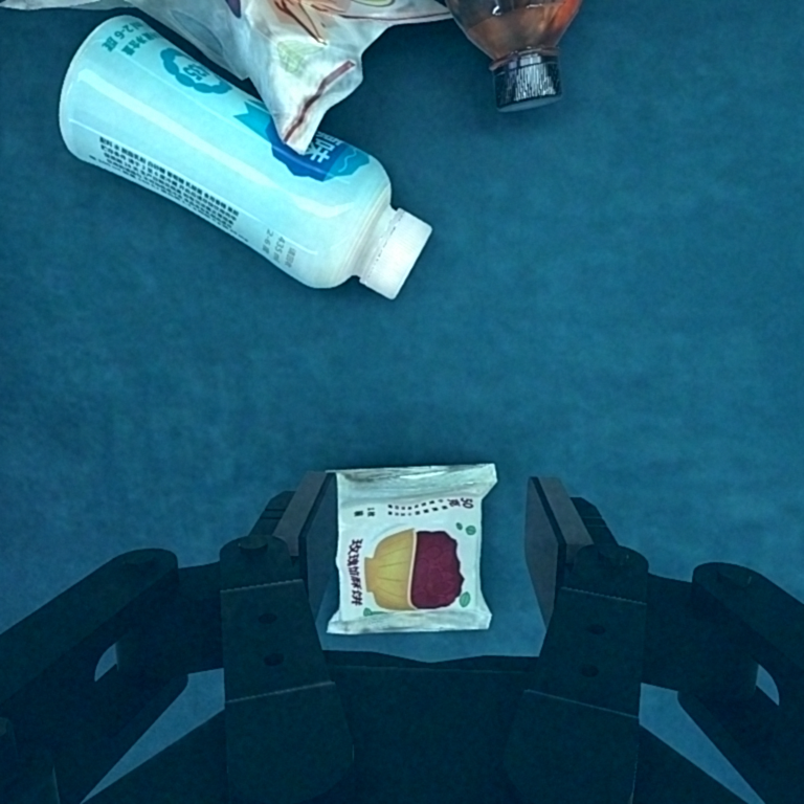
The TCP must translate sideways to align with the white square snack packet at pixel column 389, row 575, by 2 centimetres to the left.
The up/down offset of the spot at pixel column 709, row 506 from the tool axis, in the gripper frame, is 9 centimetres down.
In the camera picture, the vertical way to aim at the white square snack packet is down.
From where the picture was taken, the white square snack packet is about 38 centimetres away.
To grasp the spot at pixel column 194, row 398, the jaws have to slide left.
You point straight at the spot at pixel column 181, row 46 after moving 13 centimetres to the left and 15 centimetres up.
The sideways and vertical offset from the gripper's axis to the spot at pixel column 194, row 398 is 14 centimetres to the left and 3 centimetres down.
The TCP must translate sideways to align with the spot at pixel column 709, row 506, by 16 centimetres to the right.
